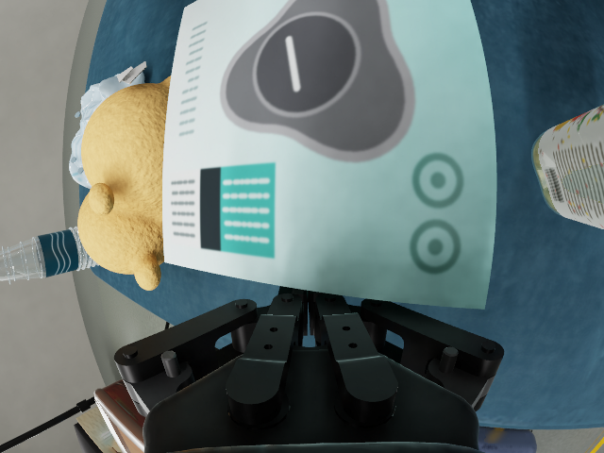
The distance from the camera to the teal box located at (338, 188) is 4 inches.
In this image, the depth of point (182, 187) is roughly 5 inches.
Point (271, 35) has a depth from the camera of 4 inches.
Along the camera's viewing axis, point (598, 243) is 5 inches out.
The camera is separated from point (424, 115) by 3 inches.
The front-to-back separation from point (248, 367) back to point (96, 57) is 12 inches.
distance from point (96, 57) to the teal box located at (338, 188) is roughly 22 inches
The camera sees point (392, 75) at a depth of 4 inches.
